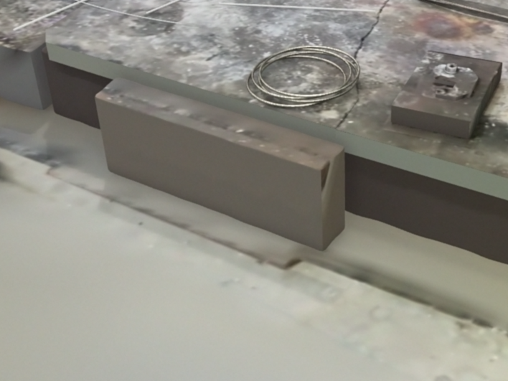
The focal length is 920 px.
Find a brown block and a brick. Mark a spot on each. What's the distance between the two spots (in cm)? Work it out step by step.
Brown block: pixel (466, 83), depth: about 52.9 cm
Brick: pixel (215, 142), depth: about 54.9 cm
Gap in the image plane: about 14.8 cm
Depth gap = 54.9 - 52.9 = 2.0 cm
Distance = sqrt(gap in the image plane^2 + depth gap^2) = sqrt(14.8^2 + 2.0^2) = 14.9 cm
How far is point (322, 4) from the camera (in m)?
0.662
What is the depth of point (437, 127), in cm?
51.4
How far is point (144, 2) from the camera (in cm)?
68.8
